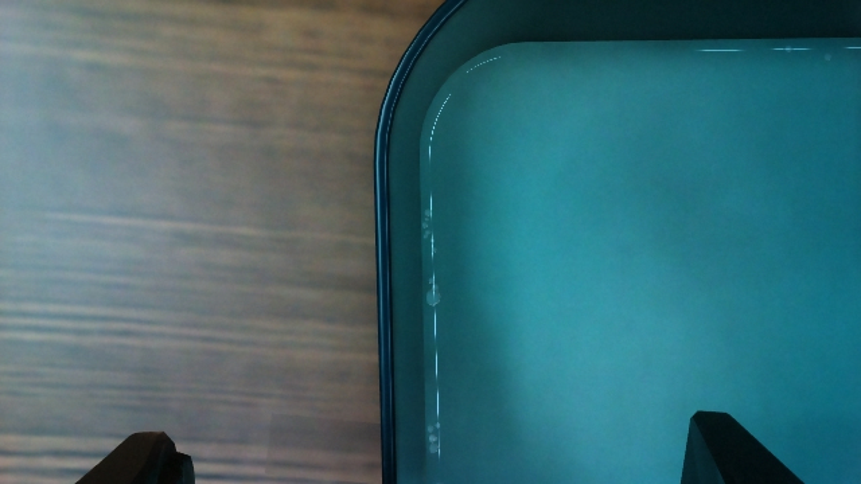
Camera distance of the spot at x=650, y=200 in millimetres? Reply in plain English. Roughly 150 mm from the viewpoint.
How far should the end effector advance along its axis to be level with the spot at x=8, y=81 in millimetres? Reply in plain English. Close to 69 mm.
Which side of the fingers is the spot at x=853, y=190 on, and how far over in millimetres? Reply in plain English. For the spot at x=853, y=190: 63 mm to the right.
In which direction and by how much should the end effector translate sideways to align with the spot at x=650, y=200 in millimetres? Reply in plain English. 32 mm to the right, approximately.
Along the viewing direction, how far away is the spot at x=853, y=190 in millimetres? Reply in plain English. 153 mm or so.
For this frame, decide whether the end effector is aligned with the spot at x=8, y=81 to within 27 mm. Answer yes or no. No.
